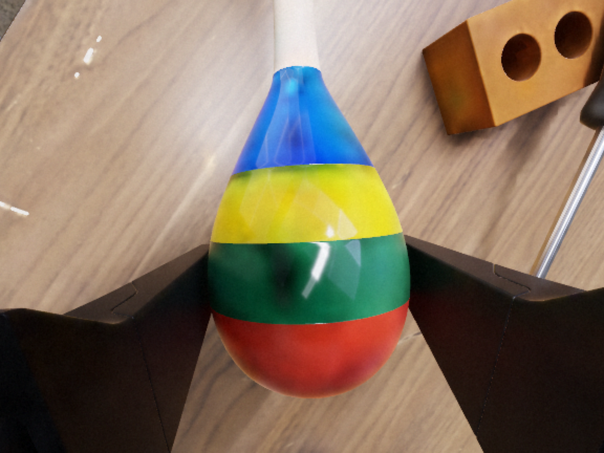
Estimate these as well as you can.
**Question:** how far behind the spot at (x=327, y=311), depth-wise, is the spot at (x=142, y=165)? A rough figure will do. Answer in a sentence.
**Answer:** Seen from the camera, the spot at (x=142, y=165) lies further off than the spot at (x=327, y=311) by about 10 centimetres.

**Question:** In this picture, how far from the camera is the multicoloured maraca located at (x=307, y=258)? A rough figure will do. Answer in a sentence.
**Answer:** In this image, the depth of the multicoloured maraca located at (x=307, y=258) is roughly 7 centimetres.

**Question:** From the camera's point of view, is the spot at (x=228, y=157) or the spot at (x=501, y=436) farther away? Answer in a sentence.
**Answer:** Of the spot at (x=501, y=436) and the spot at (x=228, y=157), the one with the larger depth is the spot at (x=228, y=157).

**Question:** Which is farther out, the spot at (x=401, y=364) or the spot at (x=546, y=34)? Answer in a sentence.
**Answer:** Given the spot at (x=401, y=364) and the spot at (x=546, y=34), the farther one from the lens is the spot at (x=401, y=364).

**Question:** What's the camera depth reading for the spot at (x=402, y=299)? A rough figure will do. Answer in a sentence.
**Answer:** Along the camera's viewing axis, the spot at (x=402, y=299) is 8 centimetres out.

